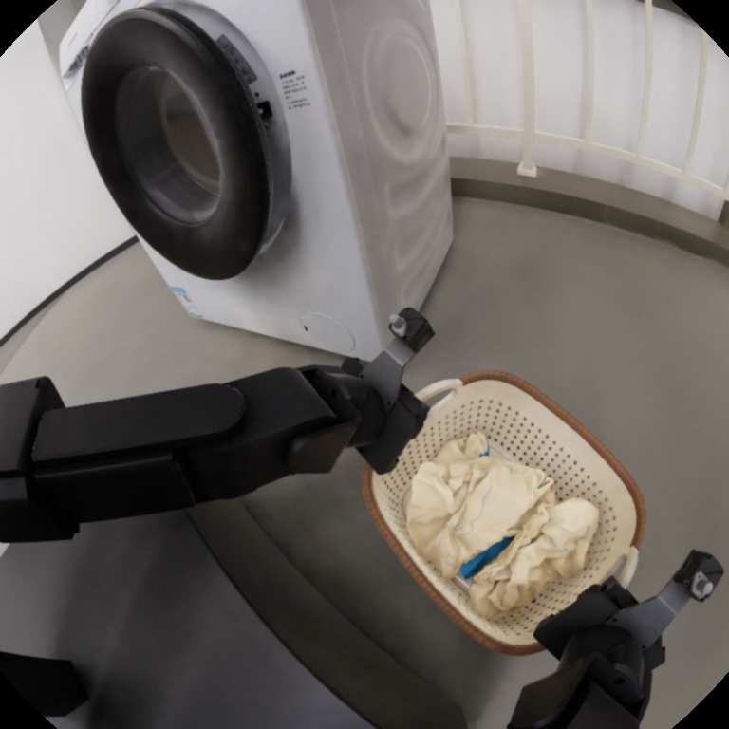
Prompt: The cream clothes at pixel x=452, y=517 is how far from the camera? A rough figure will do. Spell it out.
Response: thirty-four centimetres

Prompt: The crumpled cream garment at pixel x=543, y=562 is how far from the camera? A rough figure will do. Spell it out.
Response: thirty-one centimetres

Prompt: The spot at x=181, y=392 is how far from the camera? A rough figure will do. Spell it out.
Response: nineteen centimetres

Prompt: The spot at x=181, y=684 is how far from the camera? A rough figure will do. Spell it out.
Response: fifteen centimetres

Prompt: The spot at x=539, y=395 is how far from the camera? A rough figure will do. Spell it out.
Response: thirty-four centimetres

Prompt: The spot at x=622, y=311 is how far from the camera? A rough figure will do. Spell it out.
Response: sixty-one centimetres

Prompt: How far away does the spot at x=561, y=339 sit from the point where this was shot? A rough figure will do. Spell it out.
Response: sixty centimetres

